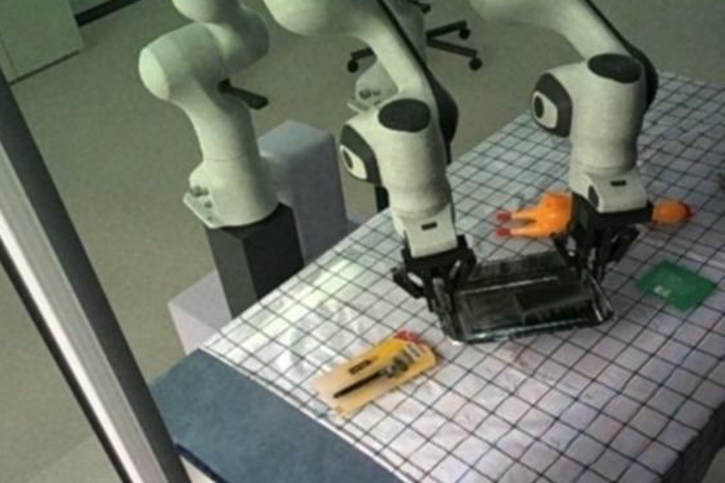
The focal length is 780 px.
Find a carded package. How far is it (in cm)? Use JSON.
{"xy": [379, 367], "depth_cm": 120.6}
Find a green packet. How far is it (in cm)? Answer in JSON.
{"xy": [682, 290], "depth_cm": 124.6}
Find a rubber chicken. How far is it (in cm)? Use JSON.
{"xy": [559, 214], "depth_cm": 137.9}
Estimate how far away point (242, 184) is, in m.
1.541
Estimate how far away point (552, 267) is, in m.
1.269
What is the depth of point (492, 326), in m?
1.189
